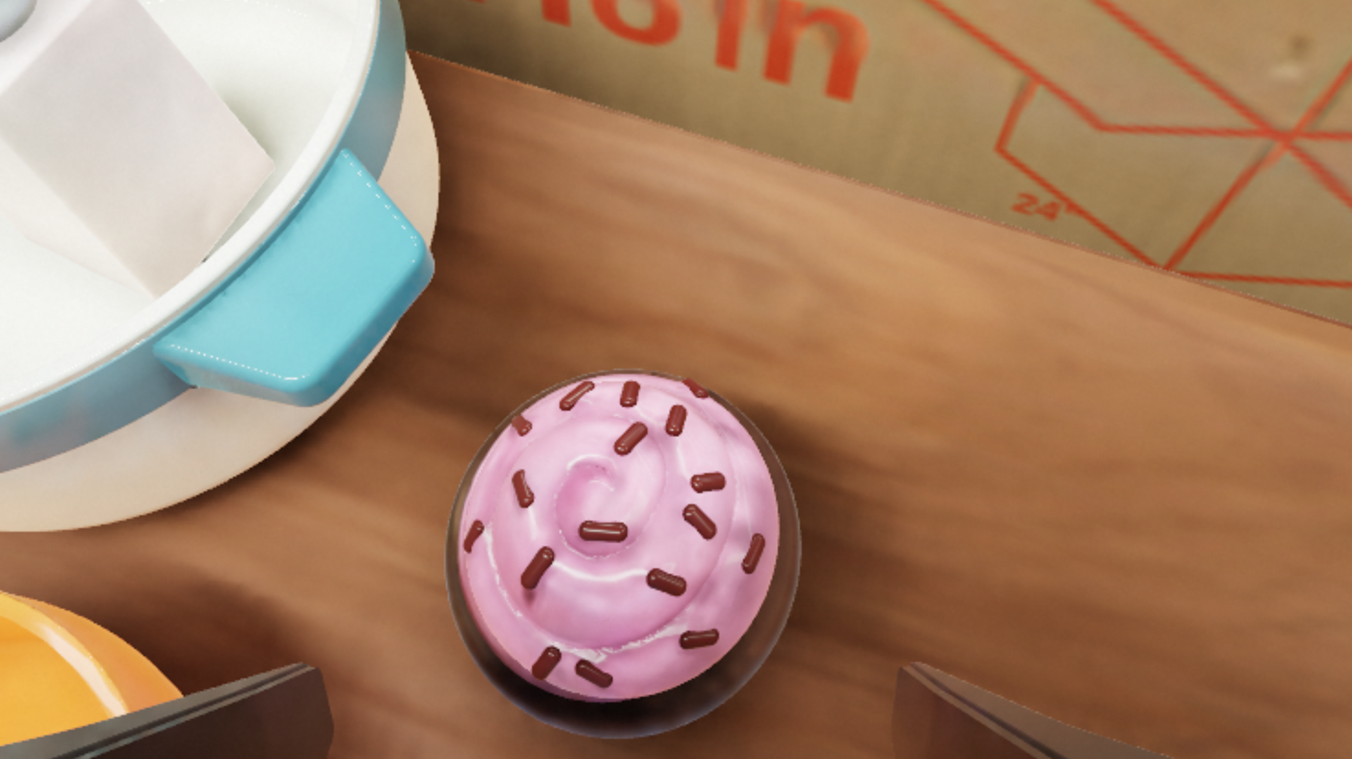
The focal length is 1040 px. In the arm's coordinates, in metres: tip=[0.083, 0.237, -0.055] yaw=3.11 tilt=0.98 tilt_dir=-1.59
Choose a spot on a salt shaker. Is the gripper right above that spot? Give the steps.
Salt shaker: pixel (35, 123)
Where the gripper would land: (621, 704)
Gap right in the picture ≈ -0.086 m
Gap up in the picture ≈ 0.077 m
Picture right, in the arm's axes = (cos(yaw), sin(yaw)) = (cos(3.11), sin(3.11)) = (-1.000, 0.032)
Picture up, in the arm's axes = (-sin(yaw), cos(yaw)) = (-0.032, -1.000)
Move = gap right × picture right + gap up × picture up = -0.086 × (-1.000, 0.032) + 0.077 × (-0.032, -1.000) = (0.084, -0.080) m
New position = tip + move = (0.083, 0.237) + (0.084, -0.080) = (0.167, 0.157) m
Length of the move = √(0.084² + (-0.080)²) = 0.116 m
Lined up (within 0.02 m)? 0.116 ≥ 0.02, so no
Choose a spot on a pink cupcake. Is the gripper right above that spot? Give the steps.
Pink cupcake: pixel (670, 539)
Where the gripper would land: (621, 704)
Gap right in the picture ≈ 0.006 m
Gap up in the picture ≈ 0.017 m
Picture right, in the arm's axes = (cos(yaw), sin(yaw)) = (cos(3.11), sin(3.11)) = (-1.000, 0.032)
Picture up, in the arm's axes = (-sin(yaw), cos(yaw)) = (-0.032, -1.000)
Move = gap right × picture right + gap up × picture up = 0.006 × (-1.000, 0.032) + 0.017 × (-0.032, -1.000) = (-0.007, -0.017) m
New position = tip + move = (0.083, 0.237) + (-0.007, -0.017) = (0.076, 0.220) m
Length of the move = √((-0.007)² + (-0.017)²) = 0.018 m
Lined up (within 0.02 m)? 0.018 < 0.02, so yes
